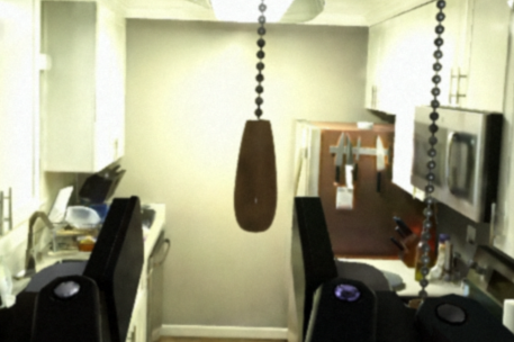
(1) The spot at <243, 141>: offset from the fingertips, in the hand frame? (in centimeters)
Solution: right 0.8 cm; up 0.3 cm; forward 5.2 cm
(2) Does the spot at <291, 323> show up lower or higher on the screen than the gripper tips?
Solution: lower
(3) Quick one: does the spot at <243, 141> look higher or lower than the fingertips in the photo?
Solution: higher
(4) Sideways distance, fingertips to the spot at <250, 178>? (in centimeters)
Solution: right 1.0 cm
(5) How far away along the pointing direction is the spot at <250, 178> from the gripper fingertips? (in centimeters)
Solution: 4.4 cm
